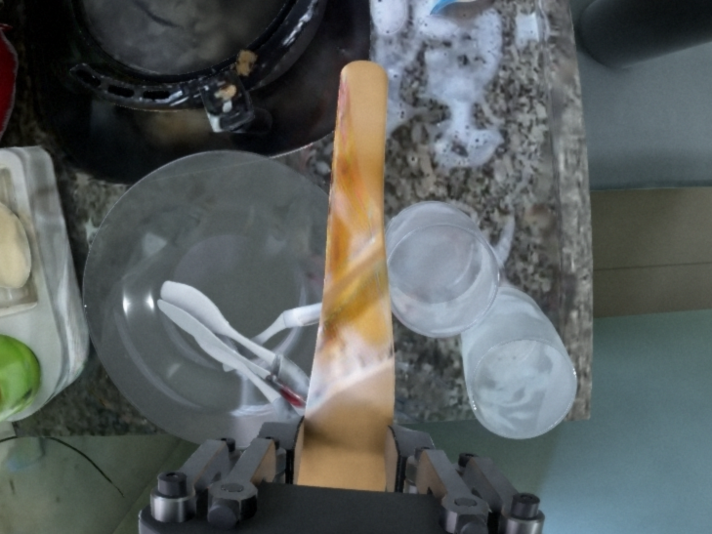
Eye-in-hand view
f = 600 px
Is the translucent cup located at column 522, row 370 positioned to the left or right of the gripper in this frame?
right
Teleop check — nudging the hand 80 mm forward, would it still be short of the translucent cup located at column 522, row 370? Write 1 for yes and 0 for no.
1
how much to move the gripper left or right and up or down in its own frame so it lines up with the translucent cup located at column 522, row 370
130 mm right / 16 mm down
